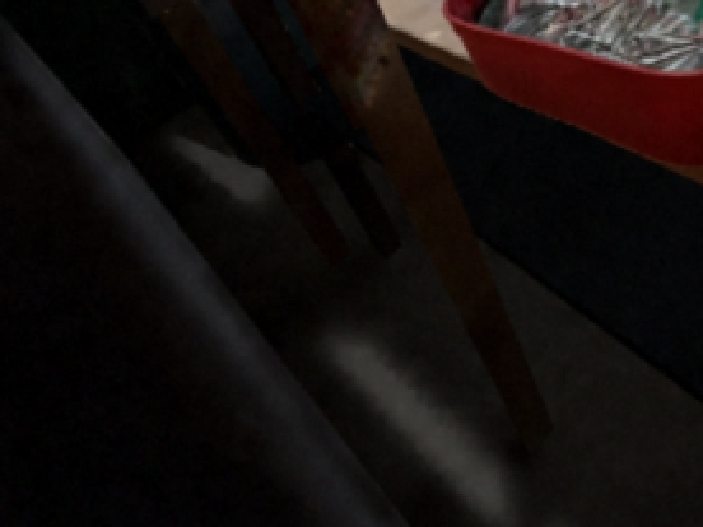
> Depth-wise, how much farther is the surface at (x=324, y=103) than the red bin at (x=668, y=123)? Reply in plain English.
The distance from the camera to the surface at (x=324, y=103) exceeds that to the red bin at (x=668, y=123) by 88.5 centimeters.
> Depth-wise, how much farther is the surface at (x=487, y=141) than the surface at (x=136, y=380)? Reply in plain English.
The distance from the camera to the surface at (x=487, y=141) exceeds that to the surface at (x=136, y=380) by 61.5 centimeters.
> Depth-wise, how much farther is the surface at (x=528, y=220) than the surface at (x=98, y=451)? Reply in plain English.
The distance from the camera to the surface at (x=528, y=220) exceeds that to the surface at (x=98, y=451) by 59.3 centimeters.
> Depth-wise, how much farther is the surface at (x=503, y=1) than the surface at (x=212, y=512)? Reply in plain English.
The distance from the camera to the surface at (x=503, y=1) exceeds that to the surface at (x=212, y=512) by 12.3 centimeters.
